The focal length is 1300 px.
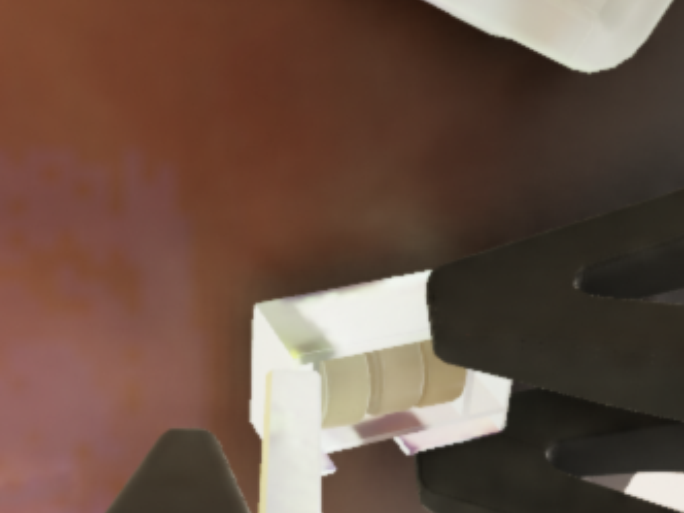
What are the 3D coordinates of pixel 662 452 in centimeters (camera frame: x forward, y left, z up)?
(16.1, -3.8, -2.3)

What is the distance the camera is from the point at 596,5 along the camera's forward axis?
0.128 m

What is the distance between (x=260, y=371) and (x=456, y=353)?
0.024 m

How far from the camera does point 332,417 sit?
0.141 metres

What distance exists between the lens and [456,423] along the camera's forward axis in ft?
0.490

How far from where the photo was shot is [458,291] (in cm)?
14.0

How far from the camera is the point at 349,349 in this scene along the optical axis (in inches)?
5.42

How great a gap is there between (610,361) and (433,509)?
29 mm

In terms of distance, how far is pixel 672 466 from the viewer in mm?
163

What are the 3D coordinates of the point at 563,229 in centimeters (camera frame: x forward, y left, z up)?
(14.8, -2.5, 0.3)

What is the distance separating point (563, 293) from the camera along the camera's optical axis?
13.7cm

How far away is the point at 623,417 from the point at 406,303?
1.27 inches

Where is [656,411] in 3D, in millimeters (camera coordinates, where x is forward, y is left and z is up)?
(129, -30, -15)

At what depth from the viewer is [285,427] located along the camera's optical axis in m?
0.124

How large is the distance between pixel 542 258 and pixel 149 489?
61 millimetres

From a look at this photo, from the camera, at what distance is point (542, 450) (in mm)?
151
